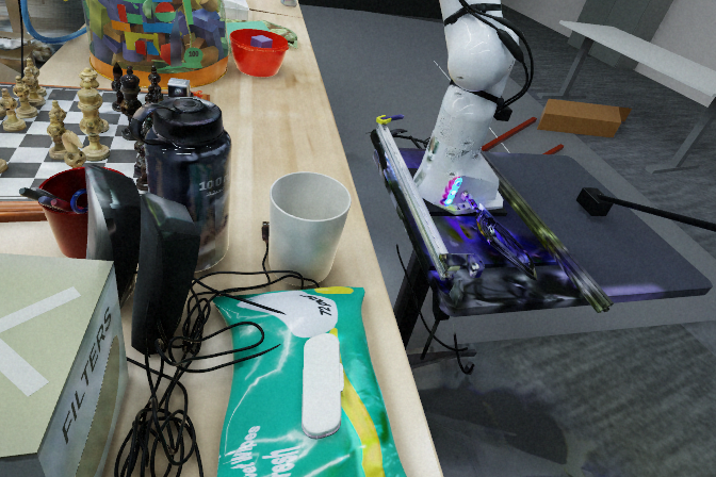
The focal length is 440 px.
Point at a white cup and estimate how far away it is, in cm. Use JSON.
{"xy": [308, 233], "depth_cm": 51.0}
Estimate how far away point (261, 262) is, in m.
0.590
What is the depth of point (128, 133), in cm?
71.8
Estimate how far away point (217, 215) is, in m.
0.521
